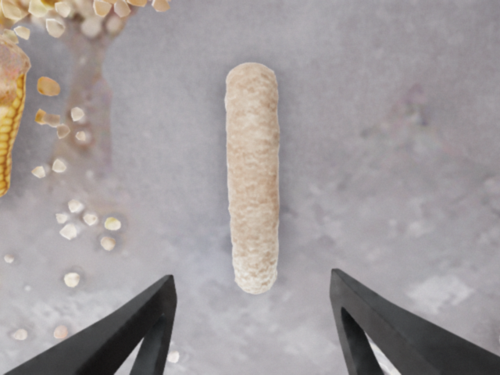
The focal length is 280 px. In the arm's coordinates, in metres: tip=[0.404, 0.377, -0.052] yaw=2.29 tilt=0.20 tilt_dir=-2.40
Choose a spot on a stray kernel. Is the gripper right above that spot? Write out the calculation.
Stray kernel: at (44, 87)
Where the gripper would land: (253, 262)
Gap right in the picture ≈ -0.100 m
Gap up in the picture ≈ 0.085 m
Picture right, in the arm's axes = (cos(yaw), sin(yaw)) = (cos(2.29), sin(2.29)) = (-0.659, 0.752)
Picture up, in the arm's axes = (-sin(yaw), cos(yaw)) = (-0.752, -0.659)
Move = gap right * picture right + gap up * picture up = -0.100 * (-0.659, 0.752) + 0.085 * (-0.752, -0.659) = (0.002, -0.131) m
New position = tip + move = (0.404, 0.377) + (0.002, -0.131) = (0.406, 0.246) m
Length of the move = sqrt(0.002^2 + (-0.131)^2) = 0.131 m
Lined up (within 0.02 m)? 0.131 >= 0.02, so no
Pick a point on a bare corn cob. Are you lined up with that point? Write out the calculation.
Bare corn cob: at (251, 101)
Where the gripper would land: (253, 262)
Gap right in the picture ≈ 0.001 m
Gap up in the picture ≈ 0.074 m
Picture right, in the arm's axes = (cos(yaw), sin(yaw)) = (cos(2.29), sin(2.29)) = (-0.659, 0.752)
Picture up, in the arm's axes = (-sin(yaw), cos(yaw)) = (-0.752, -0.659)
Move = gap right * picture right + gap up * picture up = 0.001 * (-0.659, 0.752) + 0.074 * (-0.752, -0.659) = (-0.056, -0.048) m
New position = tip + move = (0.404, 0.377) + (-0.056, -0.048) = (0.348, 0.329) m
Length of the move = sqrt((-0.056)^2 + (-0.048)^2) = 0.074 m
Lined up (within 0.02 m)? 0.074 >= 0.02, so no
